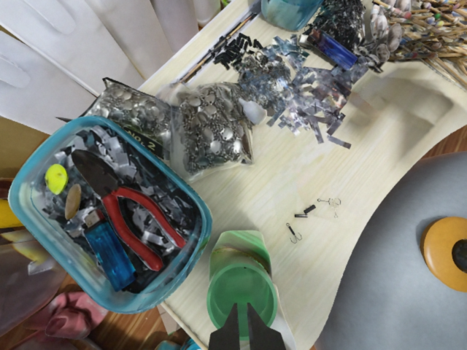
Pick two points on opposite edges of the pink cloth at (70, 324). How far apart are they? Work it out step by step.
Actual span ~ 12.3 cm
Endpoints: (51, 300), (82, 338)
Span in pixels = sqrt((82 - 51)**2 + (338 - 300)**2) = 49 px
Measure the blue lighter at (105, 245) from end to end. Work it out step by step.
Actual span ~ 8.3 cm
Endpoints: (88, 213), (127, 285)
Span in pixels = sqrt((127 - 88)**2 + (285 - 213)**2) = 82 px
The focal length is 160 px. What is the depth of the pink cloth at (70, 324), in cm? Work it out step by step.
Distance from the camera = focal length * actual span / span in pixels = 160 * 12.3 / 49 = 40.2 cm
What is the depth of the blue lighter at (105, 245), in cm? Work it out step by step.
Distance from the camera = focal length * actual span / span in pixels = 160 * 8.3 / 82 = 16.2 cm
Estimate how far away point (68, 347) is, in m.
0.43
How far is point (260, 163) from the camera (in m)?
0.23
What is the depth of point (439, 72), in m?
0.25
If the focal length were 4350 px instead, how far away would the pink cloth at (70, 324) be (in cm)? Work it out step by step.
Distance from the camera = focal length * actual span / span in pixels = 4350 * 12.3 / 49 = 1091.9 cm
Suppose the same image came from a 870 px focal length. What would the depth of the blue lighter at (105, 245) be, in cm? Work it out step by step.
Distance from the camera = focal length * actual span / span in pixels = 870 * 8.3 / 82 = 88.1 cm
